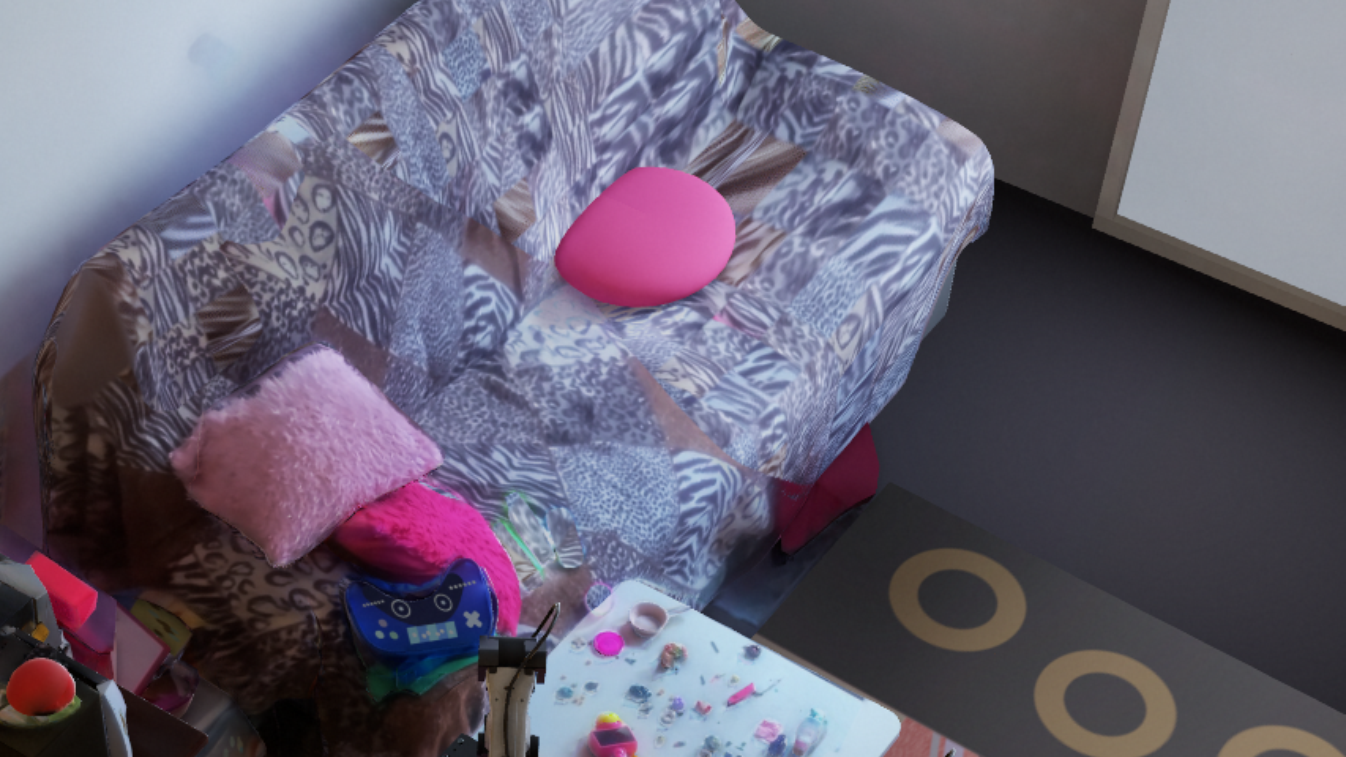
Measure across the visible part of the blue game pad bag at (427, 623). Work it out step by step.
Actual size ≈ 24.6 cm
Opposite edges: (353, 640), (498, 609)
Size in the image = sqrt((498 - 353)^2 + (640 - 609)^2) = 148 px
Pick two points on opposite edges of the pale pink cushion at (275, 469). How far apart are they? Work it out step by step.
Actual size ≈ 36.2 cm
Opposite edges: (209, 514), (387, 395)
Size in the image = sqrt((387 - 209)^2 + (514 - 395)^2) = 214 px
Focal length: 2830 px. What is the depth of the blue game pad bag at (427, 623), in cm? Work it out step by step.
Depth = focal length * actual size / size in the image = 2830 * 24.6 / 148 = 470.4 cm
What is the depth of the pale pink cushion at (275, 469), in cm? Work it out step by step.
Depth = focal length * actual size / size in the image = 2830 * 36.2 / 214 = 478.7 cm
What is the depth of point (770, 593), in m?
5.359
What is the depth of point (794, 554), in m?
5.430
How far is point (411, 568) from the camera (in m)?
4.552
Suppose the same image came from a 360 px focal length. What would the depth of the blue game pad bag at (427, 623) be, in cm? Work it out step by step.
Depth = focal length * actual size / size in the image = 360 * 24.6 / 148 = 59.8 cm
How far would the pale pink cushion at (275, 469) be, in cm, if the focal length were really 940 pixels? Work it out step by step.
Depth = focal length * actual size / size in the image = 940 * 36.2 / 214 = 159.0 cm
